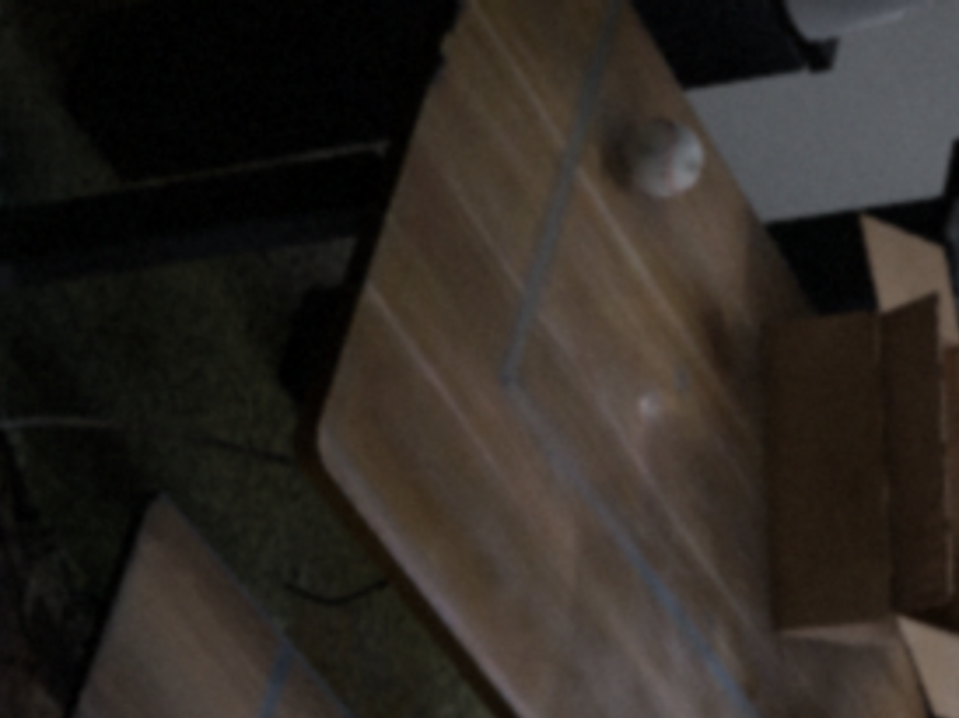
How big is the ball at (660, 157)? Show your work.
Physical size ≈ 7.6 cm
Opposite edges: (623, 157), (703, 157)
Size in pixels = 703 - 623 = 80 px
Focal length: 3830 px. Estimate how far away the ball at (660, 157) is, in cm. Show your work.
Depth = focal length × physical size / size in pixels = 3830 × 7.6 / 80 = 363.9 cm
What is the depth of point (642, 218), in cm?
364.9
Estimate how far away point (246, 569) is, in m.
4.56
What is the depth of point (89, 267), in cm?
342.5
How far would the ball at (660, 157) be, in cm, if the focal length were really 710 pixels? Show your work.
Depth = focal length × physical size / size in pixels = 710 × 7.6 / 80 = 67.5 cm
